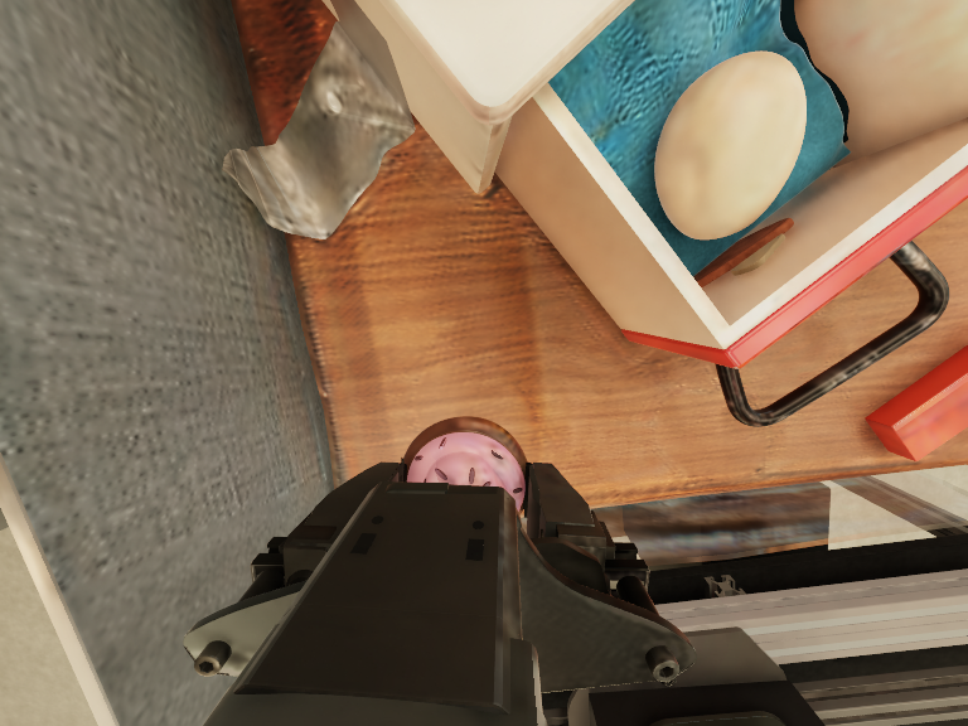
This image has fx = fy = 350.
(1) How far off is the beige egg located at (730, 122) from whoever took this picture?
Solution: 0.107m
(2) Checking: how far is the beige egg located at (730, 122) from the red box located at (935, 419)?
Solution: 0.214m
(3) Please report the distance between the lens and the red box located at (935, 419).
Solution: 0.188m
(4) Planning a pinch grasp on the beige egg located at (730, 122): how wide is it?
Solution: 0.043m
